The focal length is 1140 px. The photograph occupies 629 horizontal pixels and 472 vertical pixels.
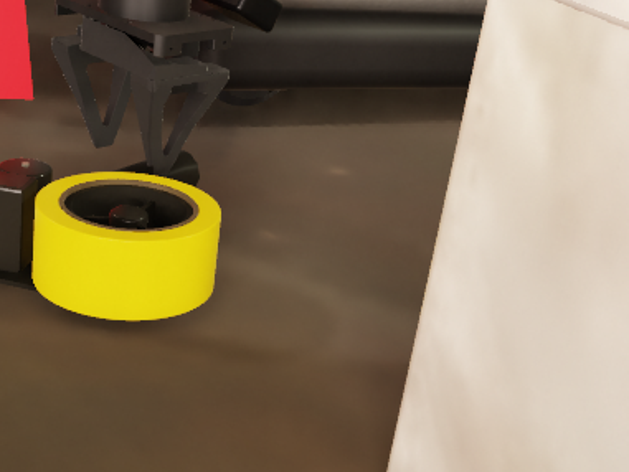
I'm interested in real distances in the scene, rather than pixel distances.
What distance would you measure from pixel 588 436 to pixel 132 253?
30.2 centimetres

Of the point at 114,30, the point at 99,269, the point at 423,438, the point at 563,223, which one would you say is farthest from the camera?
the point at 114,30

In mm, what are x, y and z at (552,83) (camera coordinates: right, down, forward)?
(82, -53, 394)

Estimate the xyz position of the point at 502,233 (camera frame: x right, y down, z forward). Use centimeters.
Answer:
(7.0, -0.1, 42.4)

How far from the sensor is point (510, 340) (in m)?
0.422

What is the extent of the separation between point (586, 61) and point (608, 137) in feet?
0.090

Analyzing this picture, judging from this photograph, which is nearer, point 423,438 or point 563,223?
point 563,223

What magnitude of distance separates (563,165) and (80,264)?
0.313 m

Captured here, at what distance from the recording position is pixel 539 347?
406mm

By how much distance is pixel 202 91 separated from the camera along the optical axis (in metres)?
0.721

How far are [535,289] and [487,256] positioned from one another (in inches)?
1.25

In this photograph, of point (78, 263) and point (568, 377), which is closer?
point (568, 377)

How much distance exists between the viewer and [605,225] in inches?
14.61

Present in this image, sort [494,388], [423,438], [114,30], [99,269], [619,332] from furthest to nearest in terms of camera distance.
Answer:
1. [114,30]
2. [99,269]
3. [423,438]
4. [494,388]
5. [619,332]

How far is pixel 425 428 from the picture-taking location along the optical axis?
481 mm

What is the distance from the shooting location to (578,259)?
38.4 centimetres

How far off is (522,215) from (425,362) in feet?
0.309

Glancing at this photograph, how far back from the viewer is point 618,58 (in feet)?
1.189

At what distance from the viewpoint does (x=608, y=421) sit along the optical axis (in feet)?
1.224

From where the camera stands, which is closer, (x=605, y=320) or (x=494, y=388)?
(x=605, y=320)

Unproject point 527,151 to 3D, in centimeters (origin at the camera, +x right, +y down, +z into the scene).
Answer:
(7.6, -3.0, 40.8)

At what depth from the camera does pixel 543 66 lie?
398 mm

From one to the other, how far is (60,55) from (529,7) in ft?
1.344
